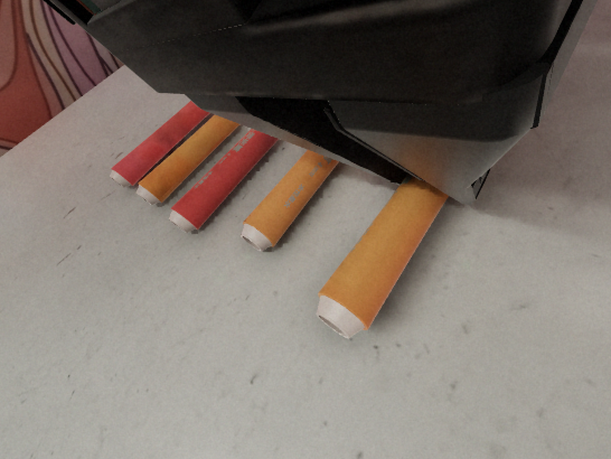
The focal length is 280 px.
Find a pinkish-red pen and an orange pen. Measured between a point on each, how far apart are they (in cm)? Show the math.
Pinkish-red pen: pixel (167, 140), depth ~ 20.5 cm
Orange pen: pixel (398, 235), depth ~ 7.8 cm
Difference across the image ~ 15.0 cm
Depth difference = 20.5 - 7.8 = 12.7 cm
Distance = sqrt(difference across the image**2 + depth difference**2) = sqrt(15.0**2 + 12.7**2) = 19.7 cm
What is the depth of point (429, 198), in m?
0.08
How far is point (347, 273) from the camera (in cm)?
7.4
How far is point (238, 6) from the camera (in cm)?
2.6
